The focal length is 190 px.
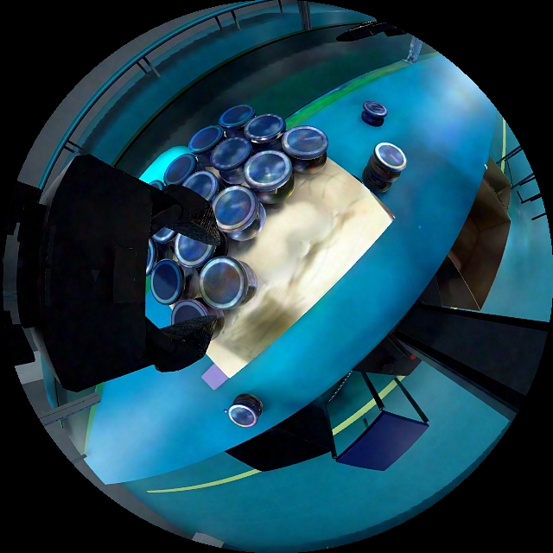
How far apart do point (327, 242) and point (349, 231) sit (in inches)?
1.29

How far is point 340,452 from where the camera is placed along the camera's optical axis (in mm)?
887

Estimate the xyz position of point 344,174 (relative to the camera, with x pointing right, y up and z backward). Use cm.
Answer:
(9.5, 14.3, -23.1)

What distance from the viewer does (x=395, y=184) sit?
30.4cm

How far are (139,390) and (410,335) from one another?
2.678ft

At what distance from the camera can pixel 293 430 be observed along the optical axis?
66.5 cm

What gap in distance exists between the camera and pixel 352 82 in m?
0.33

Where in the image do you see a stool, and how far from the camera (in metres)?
(384, 452), 0.435 metres

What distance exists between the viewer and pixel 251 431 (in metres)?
0.33

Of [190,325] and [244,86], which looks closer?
[190,325]

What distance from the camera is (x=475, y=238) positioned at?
795 millimetres

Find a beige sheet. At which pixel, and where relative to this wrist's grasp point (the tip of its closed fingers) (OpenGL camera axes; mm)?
(305, 271), offset (99, 10, -36)

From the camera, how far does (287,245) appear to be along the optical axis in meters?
0.24

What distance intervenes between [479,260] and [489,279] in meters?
0.23

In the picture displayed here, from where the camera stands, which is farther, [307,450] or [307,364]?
[307,450]

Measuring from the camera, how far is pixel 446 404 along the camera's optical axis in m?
0.77

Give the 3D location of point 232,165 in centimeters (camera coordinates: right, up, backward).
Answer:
(-5.6, 14.3, -21.3)

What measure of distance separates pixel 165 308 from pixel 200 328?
0.30 metres

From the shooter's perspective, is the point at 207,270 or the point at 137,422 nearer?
the point at 207,270
